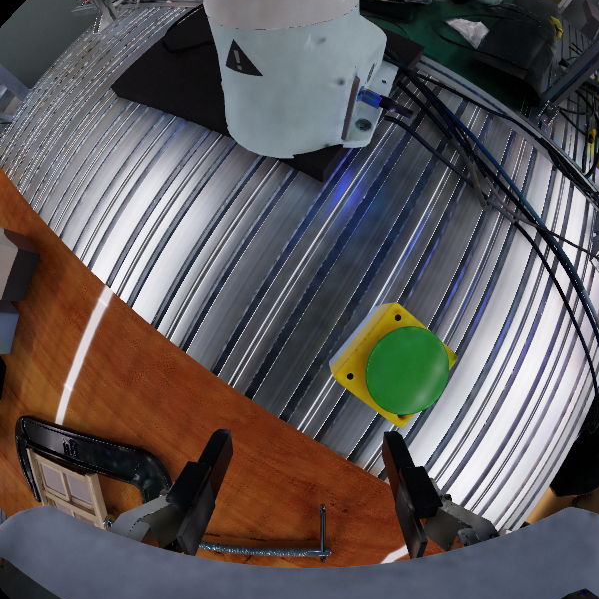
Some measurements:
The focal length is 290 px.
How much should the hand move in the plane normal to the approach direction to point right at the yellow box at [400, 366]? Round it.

0.06 m right, then 0.03 m up

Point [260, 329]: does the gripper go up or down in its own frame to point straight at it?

up

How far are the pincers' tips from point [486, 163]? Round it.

0.35 m

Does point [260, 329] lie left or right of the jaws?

left

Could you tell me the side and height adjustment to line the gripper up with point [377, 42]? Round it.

0.06 m right, then 0.31 m up

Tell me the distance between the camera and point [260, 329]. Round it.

0.27 m

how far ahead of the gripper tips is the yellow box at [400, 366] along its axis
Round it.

0.04 m

